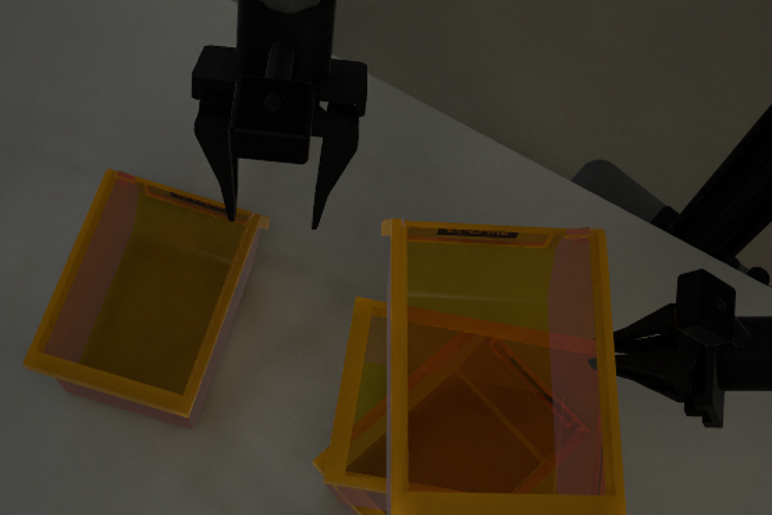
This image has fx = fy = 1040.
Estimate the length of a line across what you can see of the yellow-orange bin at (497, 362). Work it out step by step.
True span ≈ 15.2 cm
Edge pixels: (386, 373), (616, 369)
Span in pixels = √((616 − 386)² + (373 − 369)²) = 230 px
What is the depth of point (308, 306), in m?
1.078
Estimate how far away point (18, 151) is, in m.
1.095
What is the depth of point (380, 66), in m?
2.069
